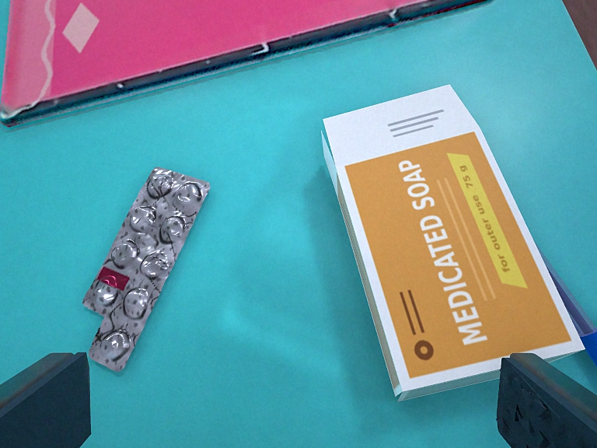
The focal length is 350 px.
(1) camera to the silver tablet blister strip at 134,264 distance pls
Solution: ~6.7 in.
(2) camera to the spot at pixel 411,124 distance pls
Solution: ~5.6 in.
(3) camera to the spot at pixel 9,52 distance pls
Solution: ~8.8 in.
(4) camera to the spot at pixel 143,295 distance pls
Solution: ~6.4 in.
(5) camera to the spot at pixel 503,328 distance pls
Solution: ~4.5 in.
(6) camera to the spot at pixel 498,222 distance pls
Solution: ~4.9 in.
